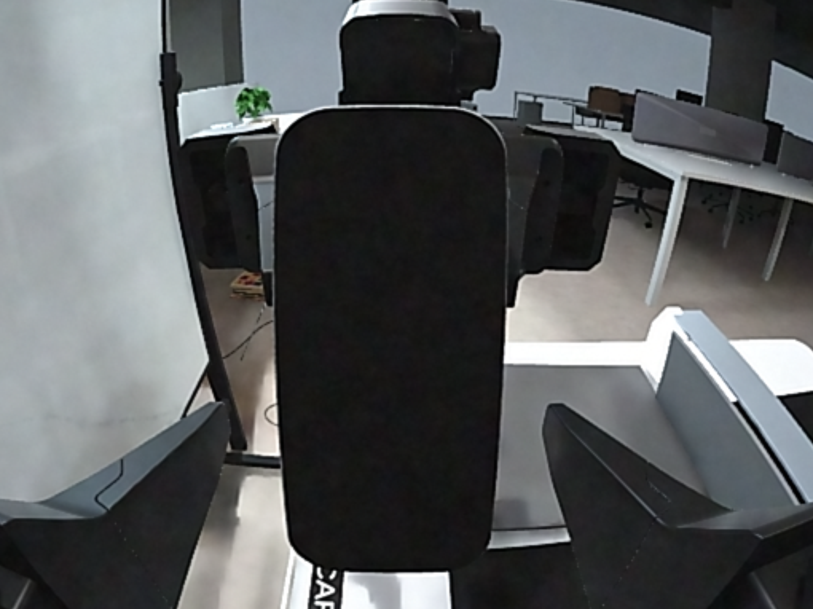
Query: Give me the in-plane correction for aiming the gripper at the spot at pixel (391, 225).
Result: 0.2 cm to the right and 5.0 cm up in the end effector's frame.
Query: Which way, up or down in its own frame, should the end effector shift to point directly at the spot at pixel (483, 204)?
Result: In the gripper's own frame, pointing straight at the spot at pixel (483, 204) requires the gripper to move up.
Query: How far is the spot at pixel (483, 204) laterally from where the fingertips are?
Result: Roughly 2.4 cm to the right for the spot at pixel (483, 204).
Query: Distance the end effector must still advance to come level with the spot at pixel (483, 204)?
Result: Estimated 1.0 cm.
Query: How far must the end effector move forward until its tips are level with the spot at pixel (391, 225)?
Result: 0.8 cm or so.
